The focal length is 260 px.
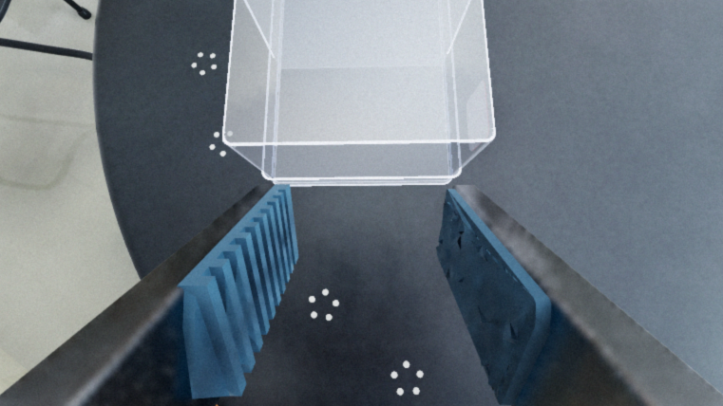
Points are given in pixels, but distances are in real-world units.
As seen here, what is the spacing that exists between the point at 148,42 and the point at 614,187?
0.285 meters

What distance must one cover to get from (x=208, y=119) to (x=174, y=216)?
0.059 metres

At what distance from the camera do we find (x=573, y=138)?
0.144m

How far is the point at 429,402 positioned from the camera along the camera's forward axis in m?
0.124

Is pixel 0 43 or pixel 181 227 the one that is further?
pixel 0 43

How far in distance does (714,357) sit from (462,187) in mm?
173

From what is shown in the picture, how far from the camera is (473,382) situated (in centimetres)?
12.5

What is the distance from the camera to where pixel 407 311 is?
13.1 centimetres

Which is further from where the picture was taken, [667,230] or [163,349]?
[667,230]

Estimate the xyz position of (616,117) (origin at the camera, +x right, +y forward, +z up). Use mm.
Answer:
(144, 145, 48)

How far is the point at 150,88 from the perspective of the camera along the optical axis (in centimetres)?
15.7

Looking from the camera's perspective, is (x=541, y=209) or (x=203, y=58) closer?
(x=541, y=209)

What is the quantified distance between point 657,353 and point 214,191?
16.5cm

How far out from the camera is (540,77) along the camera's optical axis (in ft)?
0.495

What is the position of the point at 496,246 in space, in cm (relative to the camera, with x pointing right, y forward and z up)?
(2.3, 4.4, -0.7)

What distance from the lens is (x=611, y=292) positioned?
13.0 centimetres

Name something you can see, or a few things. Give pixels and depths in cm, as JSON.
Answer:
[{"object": "black metal stand", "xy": [66, 50], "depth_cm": 73.8}]

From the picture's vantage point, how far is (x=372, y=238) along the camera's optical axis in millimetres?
138
